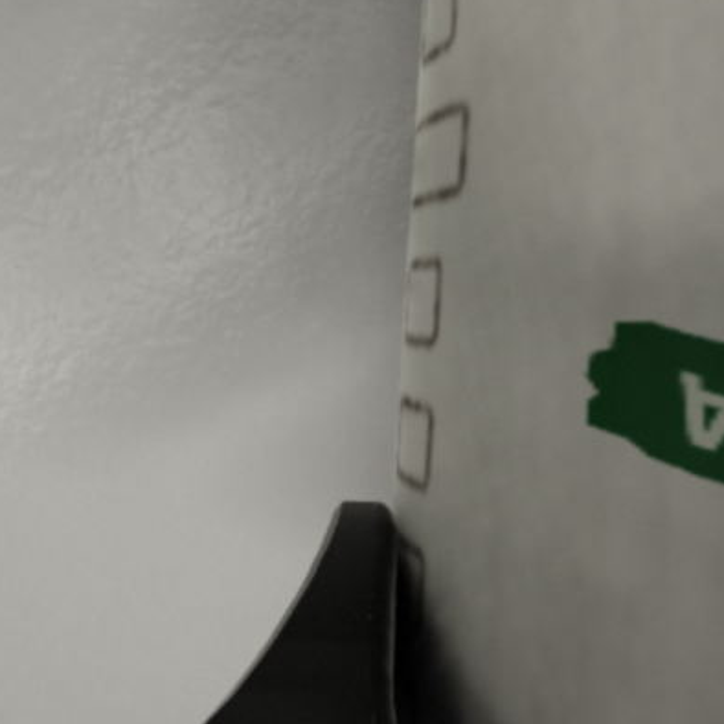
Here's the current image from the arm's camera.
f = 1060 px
A string stretched from the spot at pixel (590, 588) to the spot at pixel (4, 678) would measure 0.142 m.
Comparing the spot at pixel (21, 493) and the spot at pixel (506, 193), the smaller distance from the camera belongs to the spot at pixel (506, 193).
The distance from the camera to the spot at pixel (451, 487) comes out to 0.095 m.
From the look of it, the spot at pixel (149, 660) is 0.192 m from the camera.
